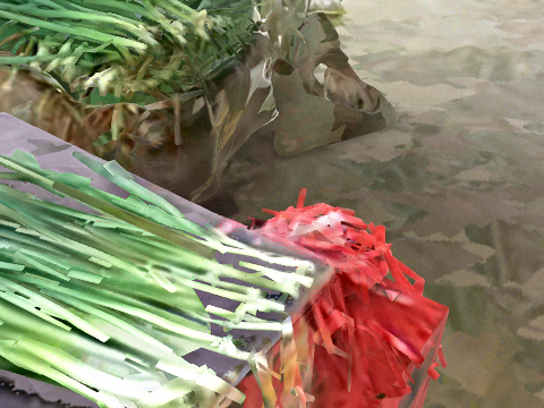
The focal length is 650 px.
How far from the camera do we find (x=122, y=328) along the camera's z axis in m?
0.363

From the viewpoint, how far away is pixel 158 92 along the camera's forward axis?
697 millimetres

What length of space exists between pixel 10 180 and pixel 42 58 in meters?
0.235

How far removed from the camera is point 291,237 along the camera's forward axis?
50.2 centimetres

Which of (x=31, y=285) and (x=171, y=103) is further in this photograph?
(x=171, y=103)

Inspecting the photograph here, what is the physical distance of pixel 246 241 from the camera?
46.4cm

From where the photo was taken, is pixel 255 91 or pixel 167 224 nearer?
pixel 167 224

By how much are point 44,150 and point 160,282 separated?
0.224 meters

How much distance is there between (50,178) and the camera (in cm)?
49.0

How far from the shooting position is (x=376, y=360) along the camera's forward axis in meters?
0.492

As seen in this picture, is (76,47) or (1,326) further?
(76,47)

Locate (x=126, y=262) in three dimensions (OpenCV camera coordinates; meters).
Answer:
(-0.092, 0.037, 0.409)

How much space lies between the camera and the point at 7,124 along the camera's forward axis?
58.8 centimetres

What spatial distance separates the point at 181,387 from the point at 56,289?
0.105 metres

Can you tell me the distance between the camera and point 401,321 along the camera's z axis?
52.7 centimetres

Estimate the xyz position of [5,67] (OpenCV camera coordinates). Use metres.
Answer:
(-0.287, -0.147, 0.701)

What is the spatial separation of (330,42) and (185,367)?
2.585ft
